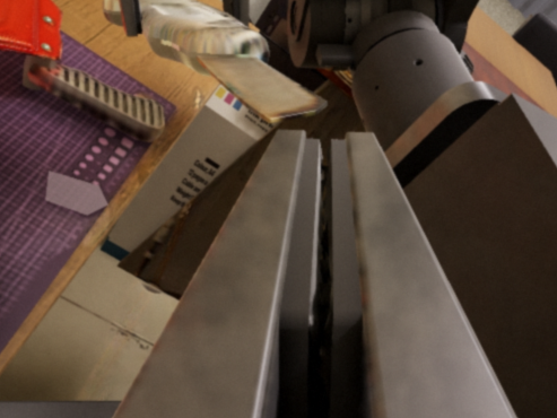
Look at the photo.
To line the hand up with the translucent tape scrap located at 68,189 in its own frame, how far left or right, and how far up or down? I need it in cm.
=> 21.5 cm to the left, 12.8 cm down
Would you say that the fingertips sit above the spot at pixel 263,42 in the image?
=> no
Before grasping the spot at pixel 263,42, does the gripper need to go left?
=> yes
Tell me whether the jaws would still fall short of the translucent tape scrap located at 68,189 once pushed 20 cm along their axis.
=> yes
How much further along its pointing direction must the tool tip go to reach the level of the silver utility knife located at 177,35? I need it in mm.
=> approx. 116 mm
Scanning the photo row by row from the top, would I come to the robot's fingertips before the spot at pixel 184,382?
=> yes
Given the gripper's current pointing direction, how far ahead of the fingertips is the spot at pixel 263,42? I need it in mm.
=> approx. 108 mm
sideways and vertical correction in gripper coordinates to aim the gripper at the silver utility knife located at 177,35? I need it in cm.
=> 5.0 cm to the left, 1.4 cm up
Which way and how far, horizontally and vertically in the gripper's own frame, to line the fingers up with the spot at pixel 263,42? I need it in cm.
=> 2.0 cm to the left, 1.3 cm up
